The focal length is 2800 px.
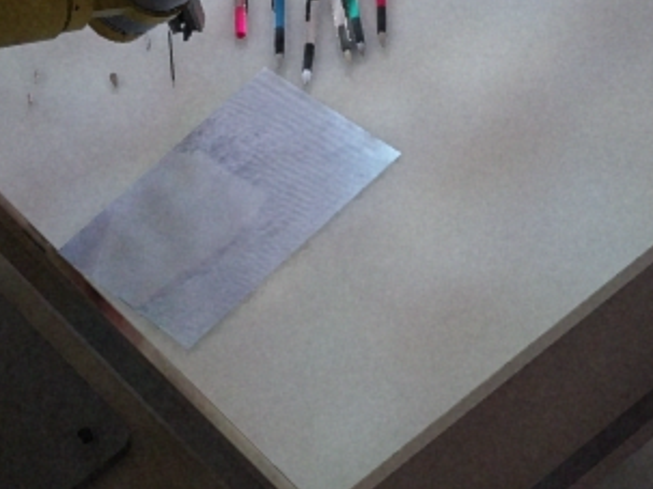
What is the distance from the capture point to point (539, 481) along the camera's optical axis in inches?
111.36

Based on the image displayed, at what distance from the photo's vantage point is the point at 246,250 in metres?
2.77

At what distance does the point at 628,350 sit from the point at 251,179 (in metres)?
0.41

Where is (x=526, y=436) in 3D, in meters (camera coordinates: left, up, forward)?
(-0.198, -0.189, 2.773)

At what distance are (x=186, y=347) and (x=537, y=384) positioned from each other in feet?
1.13

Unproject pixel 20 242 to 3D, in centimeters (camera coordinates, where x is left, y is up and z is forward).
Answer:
(35.3, 0.2, 322.4)

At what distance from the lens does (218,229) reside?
279.5cm

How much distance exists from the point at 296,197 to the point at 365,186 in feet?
0.23

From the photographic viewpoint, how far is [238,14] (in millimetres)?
2965

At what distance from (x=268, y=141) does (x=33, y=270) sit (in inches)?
18.01

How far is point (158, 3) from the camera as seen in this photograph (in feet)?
8.04

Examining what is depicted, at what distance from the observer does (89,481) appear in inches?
124.73

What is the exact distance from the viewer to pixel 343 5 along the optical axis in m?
2.94

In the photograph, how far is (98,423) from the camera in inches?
126.15

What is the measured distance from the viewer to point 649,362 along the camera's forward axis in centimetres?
283.5

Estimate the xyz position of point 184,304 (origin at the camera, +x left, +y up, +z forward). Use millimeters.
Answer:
(140, -59, 2745)
